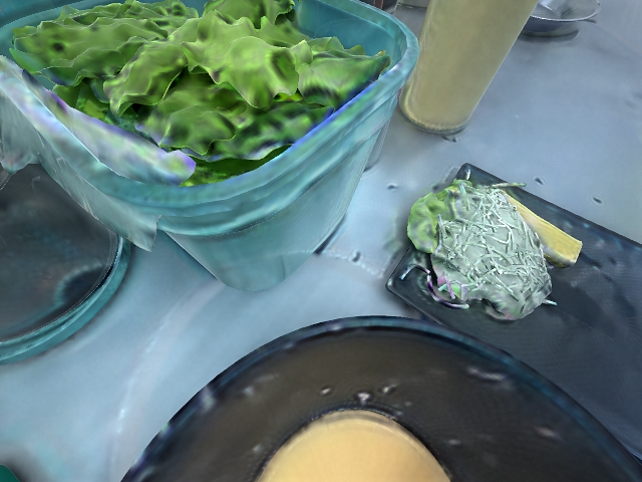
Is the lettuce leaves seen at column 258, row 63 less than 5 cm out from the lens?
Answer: No
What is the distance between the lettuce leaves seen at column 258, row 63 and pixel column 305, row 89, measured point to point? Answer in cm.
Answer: 1.9
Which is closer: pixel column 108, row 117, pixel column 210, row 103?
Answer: pixel column 210, row 103
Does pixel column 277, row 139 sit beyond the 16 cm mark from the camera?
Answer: No
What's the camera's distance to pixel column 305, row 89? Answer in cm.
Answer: 10.0
